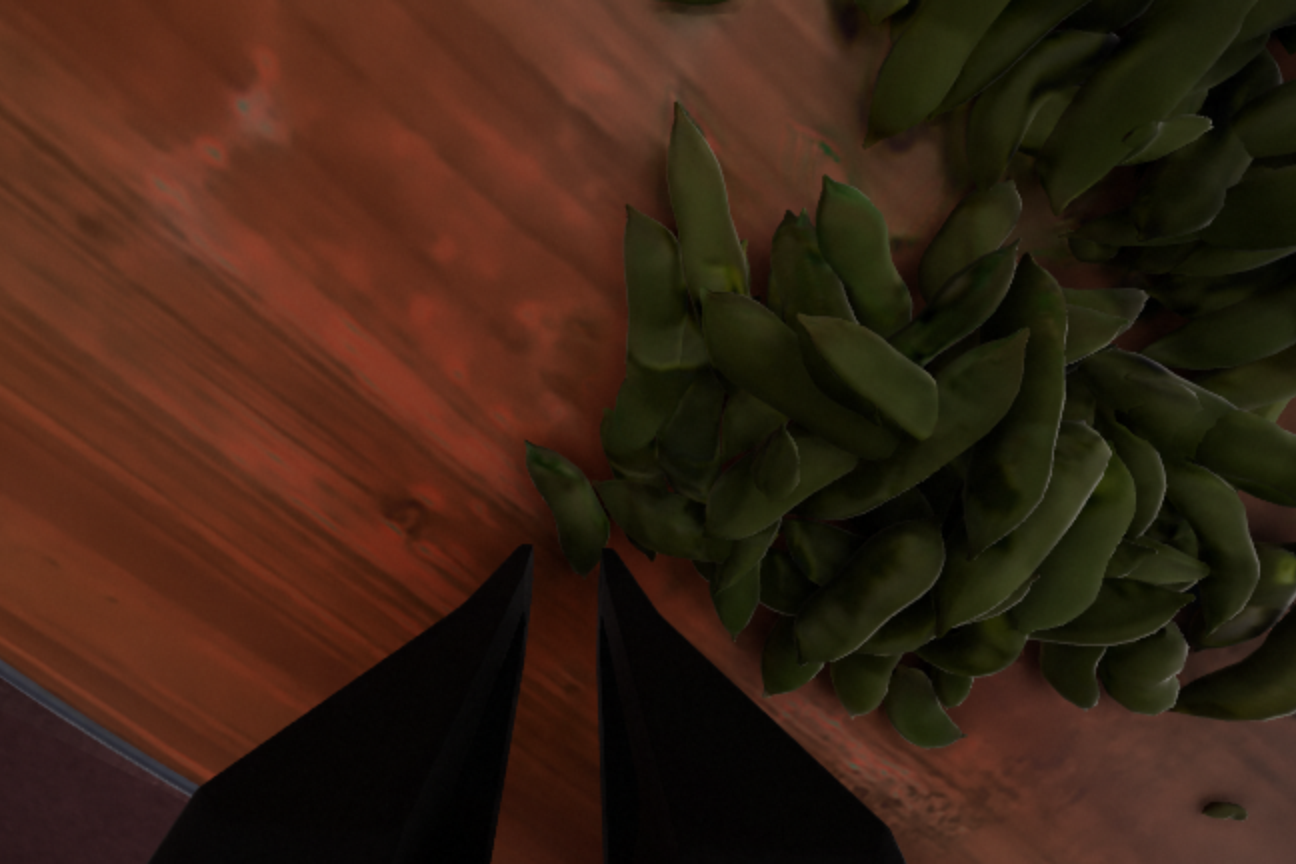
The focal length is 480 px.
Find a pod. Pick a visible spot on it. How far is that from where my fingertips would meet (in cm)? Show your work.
Where the fingertips would meet: at (566, 568), depth ~ 11.5 cm
Pod: at (593, 525), depth ~ 10.8 cm
Forward = object depth - fingertip depth = 10.8 - 11.5 = -0.7 cm
Right of the fingertips ~ 0.6 cm
Down from the fingertips ~ -1.1 cm
Straight-line distance = sqrt(forward**2 + right**2 + down**2) = sqrt((-0.7)**2 + 0.6**2 + (-1.1)**2) = 1.4 cm
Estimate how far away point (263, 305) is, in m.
0.110
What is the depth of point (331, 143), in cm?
10.2
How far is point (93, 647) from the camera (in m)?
0.131
